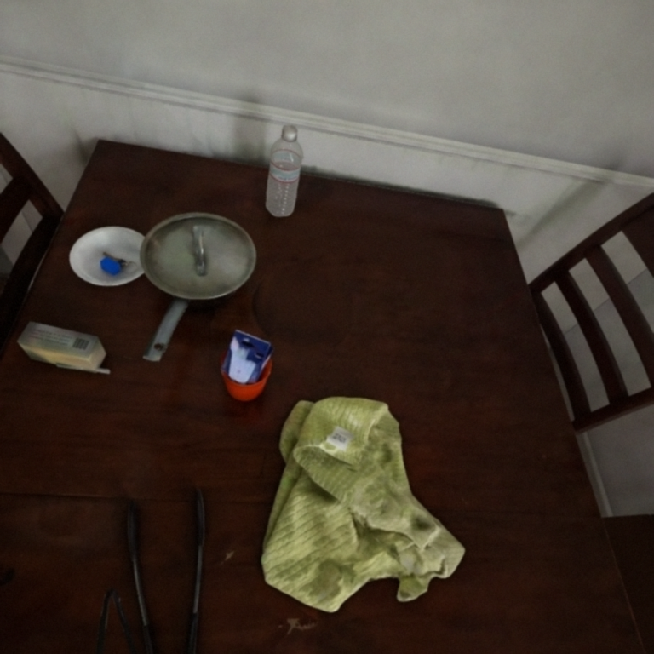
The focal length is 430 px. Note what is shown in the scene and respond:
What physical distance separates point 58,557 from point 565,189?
4.154 ft

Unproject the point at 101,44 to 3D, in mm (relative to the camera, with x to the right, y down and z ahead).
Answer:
(-430, -539, 826)

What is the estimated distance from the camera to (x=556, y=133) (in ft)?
3.18

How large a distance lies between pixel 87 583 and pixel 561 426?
796 millimetres

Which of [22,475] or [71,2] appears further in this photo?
[71,2]

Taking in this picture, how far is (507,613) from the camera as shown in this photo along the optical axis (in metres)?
0.62

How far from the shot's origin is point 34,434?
62.6 centimetres

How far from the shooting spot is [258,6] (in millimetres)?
770

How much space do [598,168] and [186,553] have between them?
3.890 ft

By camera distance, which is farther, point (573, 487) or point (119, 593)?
point (573, 487)

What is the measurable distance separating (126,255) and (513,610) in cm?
86.7

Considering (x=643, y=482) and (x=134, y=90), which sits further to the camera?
(x=643, y=482)

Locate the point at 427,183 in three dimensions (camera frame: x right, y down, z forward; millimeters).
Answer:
(252, -359, 1081)

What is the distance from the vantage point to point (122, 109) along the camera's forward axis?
0.93 meters

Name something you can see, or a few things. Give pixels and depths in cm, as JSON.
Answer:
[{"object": "steel pot lid", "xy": [185, 243], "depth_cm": 74.9}, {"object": "small white box", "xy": [65, 352], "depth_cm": 64.1}, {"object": "clear plastic bottle", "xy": [280, 192], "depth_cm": 88.4}, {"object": "green towel", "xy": [329, 450], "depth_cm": 64.3}, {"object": "chair", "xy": [640, 239], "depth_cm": 95.0}, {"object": "white bowl", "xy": [94, 246], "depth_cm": 80.0}]

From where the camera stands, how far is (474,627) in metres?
0.60

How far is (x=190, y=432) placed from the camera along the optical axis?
2.198 ft

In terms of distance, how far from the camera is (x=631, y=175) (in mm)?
1061
